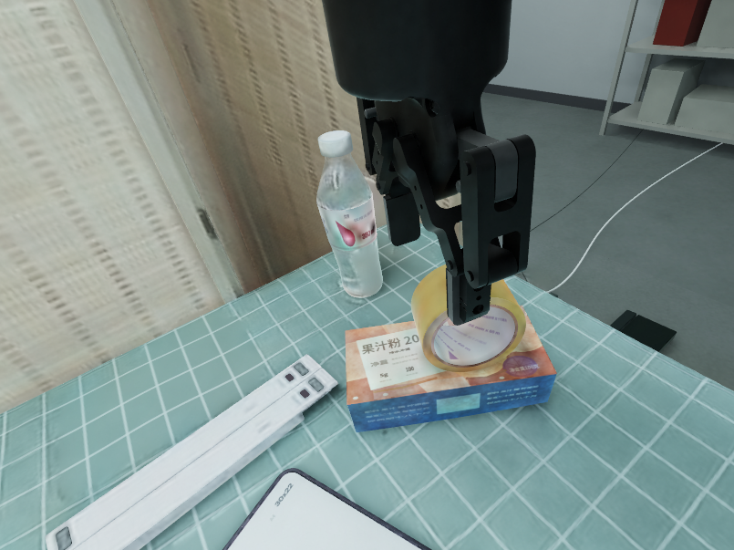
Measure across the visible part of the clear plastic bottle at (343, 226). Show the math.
True size ≈ 6.2 cm
Edges: (325, 230), (375, 222)
Apparent size = √((375 - 325)² + (230 - 222)²) = 51 px
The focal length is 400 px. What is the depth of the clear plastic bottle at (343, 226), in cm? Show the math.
Distance from the camera = focal length × true size / apparent size = 400 × 6.2 / 51 = 48.6 cm
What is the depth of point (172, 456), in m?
0.38
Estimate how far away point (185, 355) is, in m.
0.50
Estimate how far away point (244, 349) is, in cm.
49.9
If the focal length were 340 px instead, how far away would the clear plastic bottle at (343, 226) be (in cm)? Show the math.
Distance from the camera = focal length × true size / apparent size = 340 × 6.2 / 51 = 41.3 cm
